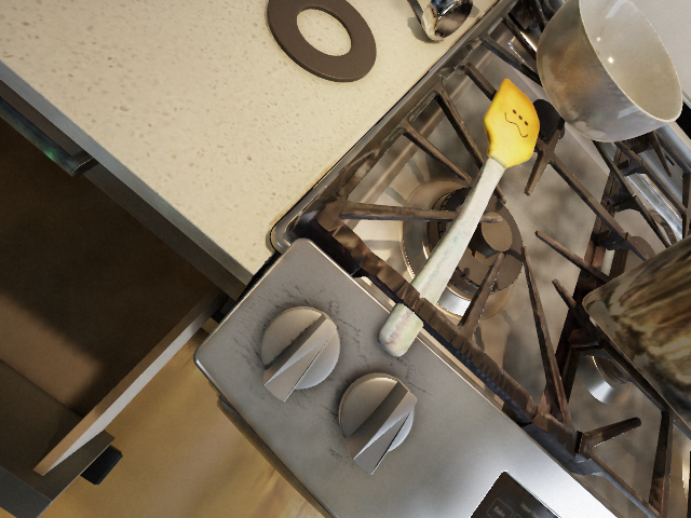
[request] how far away is the spatula @ (501, 125) from the camera in this shot
[reply] around 12.6 in
[request] Could you work out the distance between the point at (244, 186) and the bowl @ (621, 56)?
[reply] around 19.6 in
[request] How much distance separates the camera from the point at (234, 329)?
[reply] around 8.5 in
